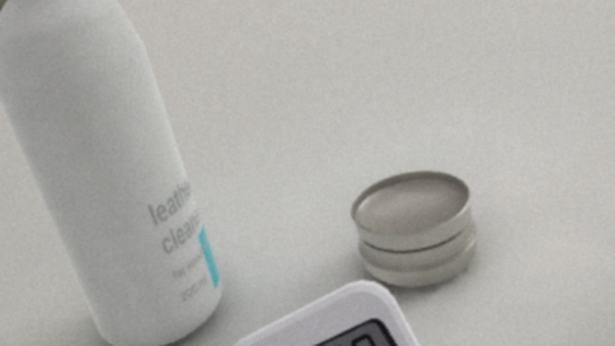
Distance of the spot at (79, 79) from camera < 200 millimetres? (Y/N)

N

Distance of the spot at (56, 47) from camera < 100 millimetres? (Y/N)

N

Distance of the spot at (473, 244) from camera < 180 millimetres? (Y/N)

N

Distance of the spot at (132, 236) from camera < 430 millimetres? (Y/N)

Y

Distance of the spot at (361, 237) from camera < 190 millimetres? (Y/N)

N

